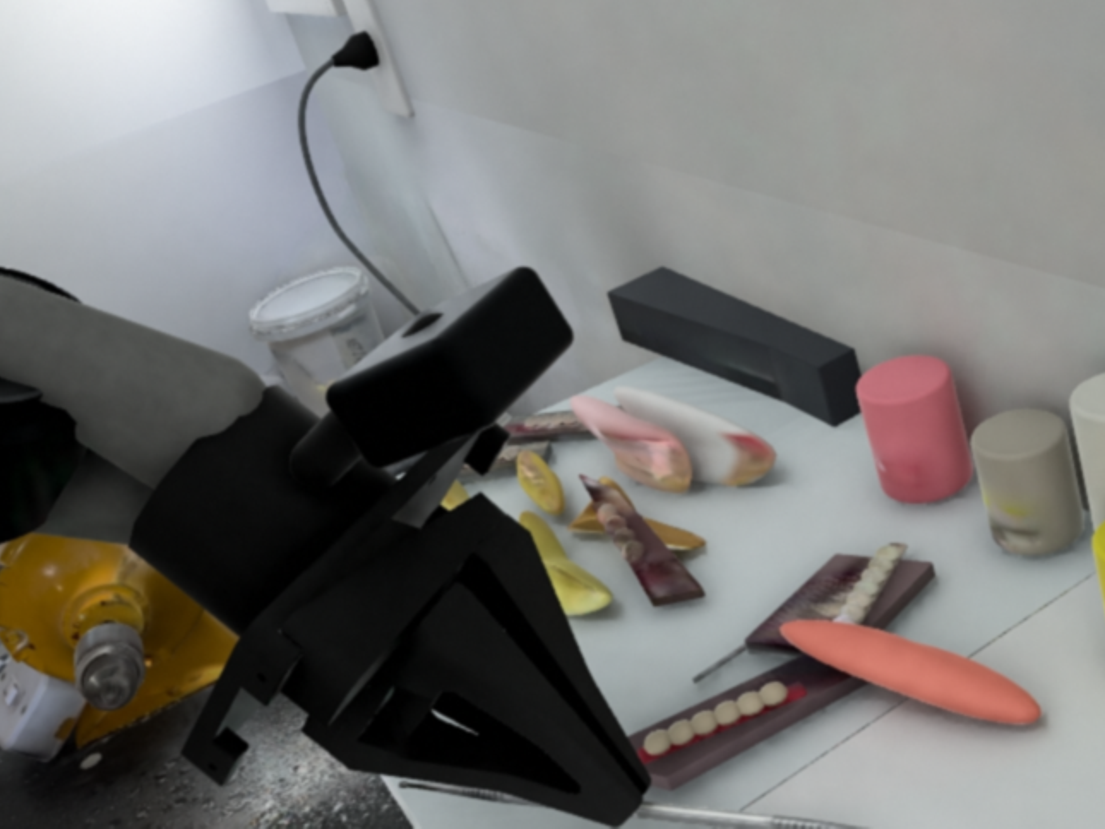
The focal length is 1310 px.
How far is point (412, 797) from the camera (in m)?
0.418
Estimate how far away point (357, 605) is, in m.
0.313
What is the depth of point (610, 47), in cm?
66.0
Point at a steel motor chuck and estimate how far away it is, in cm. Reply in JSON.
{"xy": [117, 682], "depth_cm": 77.7}
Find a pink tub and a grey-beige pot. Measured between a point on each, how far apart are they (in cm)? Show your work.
Pink tub: at (903, 413), depth ≈ 47.5 cm
Grey-beige pot: at (1025, 456), depth ≈ 42.8 cm
Offset in the image plane ≈ 3.3 cm
Depth offset = 47.5 - 42.8 = 4.7 cm
Straight-line distance = √(offset in the image plane² + depth offset²) = √(3.3² + 4.7²) = 5.7 cm
